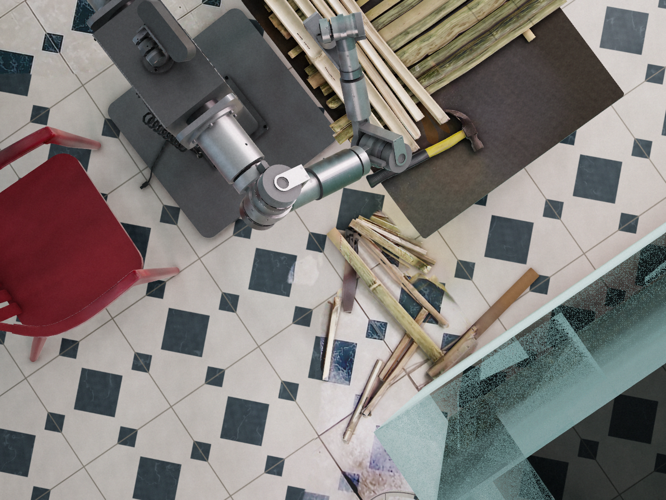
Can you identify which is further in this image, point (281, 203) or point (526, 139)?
point (526, 139)

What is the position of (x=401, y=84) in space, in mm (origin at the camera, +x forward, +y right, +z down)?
(4393, 173, -418)

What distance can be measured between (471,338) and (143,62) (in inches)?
56.93

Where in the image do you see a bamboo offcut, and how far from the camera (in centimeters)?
(489, 318), 486.1 centimeters

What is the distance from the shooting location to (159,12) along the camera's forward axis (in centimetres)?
370.8

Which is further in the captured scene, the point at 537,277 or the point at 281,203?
the point at 537,277

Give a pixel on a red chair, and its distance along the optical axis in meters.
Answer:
(75, 264), 4.684 meters

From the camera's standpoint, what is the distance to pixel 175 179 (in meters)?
4.925

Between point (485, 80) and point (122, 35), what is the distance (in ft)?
3.299

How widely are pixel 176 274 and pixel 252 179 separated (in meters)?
1.090

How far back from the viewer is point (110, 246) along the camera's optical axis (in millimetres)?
4680

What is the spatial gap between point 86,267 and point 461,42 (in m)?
1.181

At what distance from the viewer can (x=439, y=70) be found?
438.8 cm

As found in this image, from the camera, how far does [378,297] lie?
16.003 feet

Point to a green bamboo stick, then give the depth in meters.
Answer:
(417, 336), 4.861 meters

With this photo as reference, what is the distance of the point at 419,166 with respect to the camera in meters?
4.401

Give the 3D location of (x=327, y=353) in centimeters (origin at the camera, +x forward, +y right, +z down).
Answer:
(488.9, -1.7, 29.2)

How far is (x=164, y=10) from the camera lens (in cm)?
373.3

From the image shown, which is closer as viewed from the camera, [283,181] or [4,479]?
[283,181]

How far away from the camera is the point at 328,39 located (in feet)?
13.261

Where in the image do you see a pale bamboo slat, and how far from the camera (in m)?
(401,115), 4.383 m
